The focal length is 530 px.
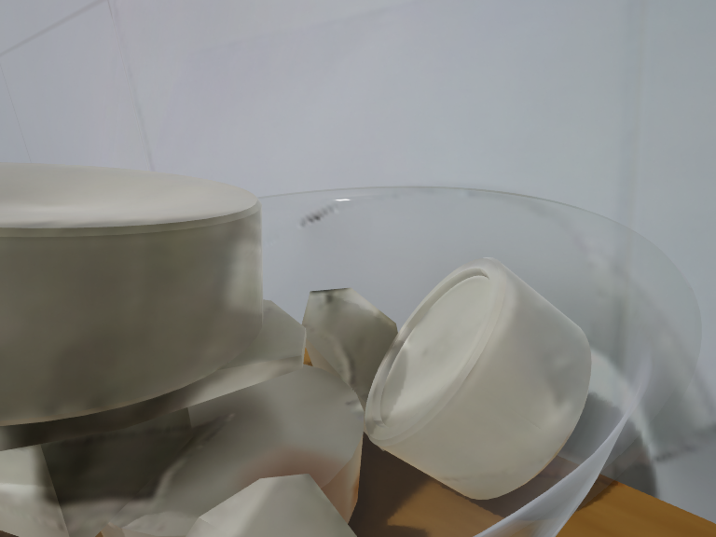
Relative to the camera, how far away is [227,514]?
0.311 ft

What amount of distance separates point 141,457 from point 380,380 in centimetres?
6.3

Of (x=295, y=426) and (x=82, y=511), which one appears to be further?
(x=295, y=426)

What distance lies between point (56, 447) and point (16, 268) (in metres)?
0.046

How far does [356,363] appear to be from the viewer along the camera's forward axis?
6.42 inches

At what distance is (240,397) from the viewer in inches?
6.16

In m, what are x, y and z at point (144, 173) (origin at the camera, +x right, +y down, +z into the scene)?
(-0.056, -0.025, 0.139)

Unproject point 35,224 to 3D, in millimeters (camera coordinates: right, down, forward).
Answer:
(-45, -6, 74)

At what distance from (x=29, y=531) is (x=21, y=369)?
57mm

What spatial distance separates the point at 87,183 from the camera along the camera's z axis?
125 millimetres

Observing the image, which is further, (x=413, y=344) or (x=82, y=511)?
(x=413, y=344)

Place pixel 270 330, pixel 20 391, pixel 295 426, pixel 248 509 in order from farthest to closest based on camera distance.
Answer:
pixel 295 426 → pixel 270 330 → pixel 248 509 → pixel 20 391

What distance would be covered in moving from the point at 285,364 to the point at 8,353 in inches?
1.92

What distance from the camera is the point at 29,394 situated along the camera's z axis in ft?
0.245

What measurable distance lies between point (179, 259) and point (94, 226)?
1.3cm

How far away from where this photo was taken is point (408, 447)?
0.114 metres

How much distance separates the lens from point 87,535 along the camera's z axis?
0.108m

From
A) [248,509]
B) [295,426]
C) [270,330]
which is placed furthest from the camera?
[295,426]

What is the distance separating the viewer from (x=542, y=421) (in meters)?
0.109

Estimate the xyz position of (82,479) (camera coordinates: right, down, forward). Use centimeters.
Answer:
(-5.5, 4.2, 10.6)

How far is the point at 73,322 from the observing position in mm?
75

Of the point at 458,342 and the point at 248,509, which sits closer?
the point at 248,509

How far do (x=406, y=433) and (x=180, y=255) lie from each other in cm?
6.0
